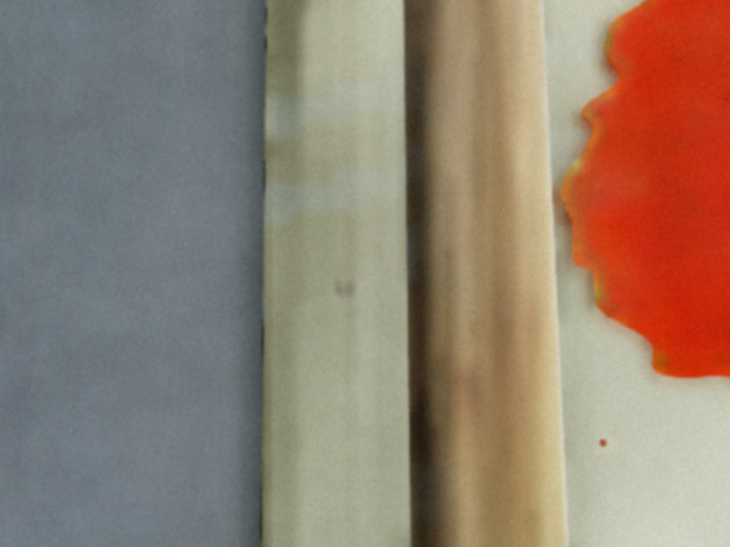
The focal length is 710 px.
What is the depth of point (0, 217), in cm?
17.3
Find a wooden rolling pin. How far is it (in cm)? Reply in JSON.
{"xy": [475, 67], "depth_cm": 11.7}
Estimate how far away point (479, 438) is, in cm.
10.7
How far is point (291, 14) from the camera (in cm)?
17.2
